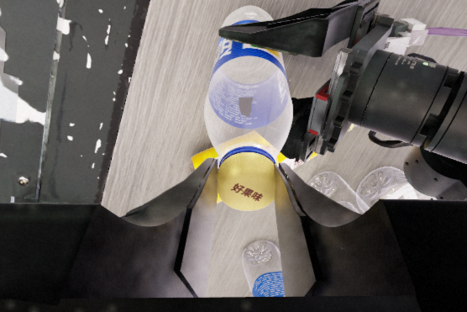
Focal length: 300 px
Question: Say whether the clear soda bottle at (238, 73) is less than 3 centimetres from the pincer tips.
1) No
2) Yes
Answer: 1)

